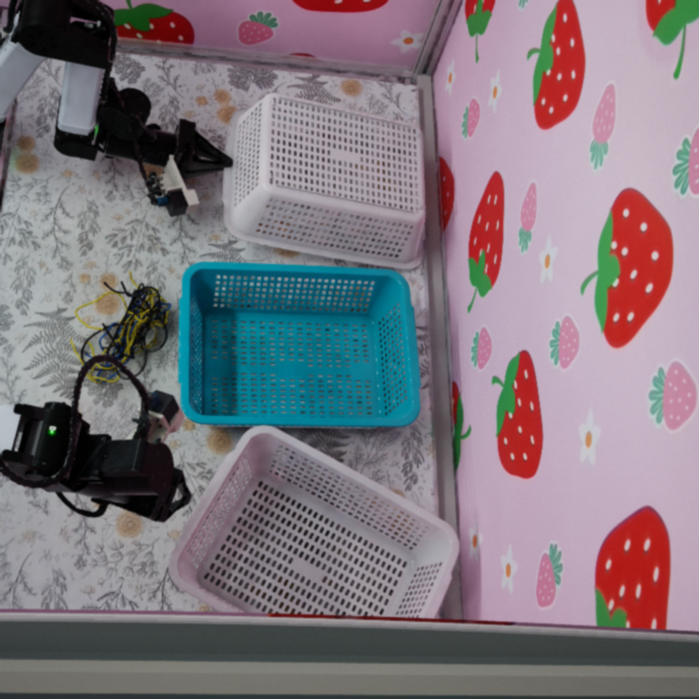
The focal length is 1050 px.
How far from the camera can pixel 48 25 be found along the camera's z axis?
139.2 cm

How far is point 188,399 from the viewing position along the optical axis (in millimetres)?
1504

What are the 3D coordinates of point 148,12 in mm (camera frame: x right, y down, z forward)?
(-358, -602, 1872)

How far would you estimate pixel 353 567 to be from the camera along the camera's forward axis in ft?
5.07

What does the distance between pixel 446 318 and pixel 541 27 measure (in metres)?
0.54

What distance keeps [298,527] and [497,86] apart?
2.412ft

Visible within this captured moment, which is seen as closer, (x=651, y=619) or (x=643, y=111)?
(x=651, y=619)

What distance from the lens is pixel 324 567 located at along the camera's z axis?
1.54 m

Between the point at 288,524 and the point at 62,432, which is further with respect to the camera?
the point at 288,524

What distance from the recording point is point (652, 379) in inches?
40.64

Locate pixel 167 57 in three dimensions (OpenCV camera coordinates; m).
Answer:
(-0.337, -0.539, 1.939)

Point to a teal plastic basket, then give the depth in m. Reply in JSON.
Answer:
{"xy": [382, 300], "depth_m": 1.690}

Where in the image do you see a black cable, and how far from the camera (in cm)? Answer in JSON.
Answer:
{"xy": [138, 306], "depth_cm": 158.6}

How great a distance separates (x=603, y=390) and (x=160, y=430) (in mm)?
534

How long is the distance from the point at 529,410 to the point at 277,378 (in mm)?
448

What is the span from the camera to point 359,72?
2.01 meters

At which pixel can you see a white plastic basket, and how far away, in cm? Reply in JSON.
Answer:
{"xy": [247, 215], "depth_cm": 167.1}

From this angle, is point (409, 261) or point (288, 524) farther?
point (409, 261)

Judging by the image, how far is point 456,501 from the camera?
1657mm

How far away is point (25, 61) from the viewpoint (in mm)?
1479
